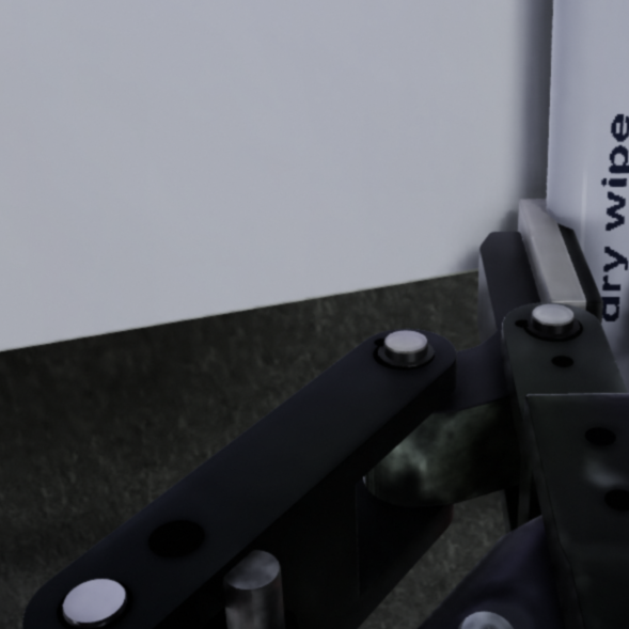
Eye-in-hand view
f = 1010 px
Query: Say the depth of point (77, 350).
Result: 100.7cm from the camera.
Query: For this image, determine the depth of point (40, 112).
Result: Maybe 17.0cm.
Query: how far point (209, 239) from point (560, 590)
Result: Close to 10.5cm.
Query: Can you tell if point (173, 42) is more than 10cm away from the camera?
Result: Yes.
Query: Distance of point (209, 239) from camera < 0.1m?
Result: No.
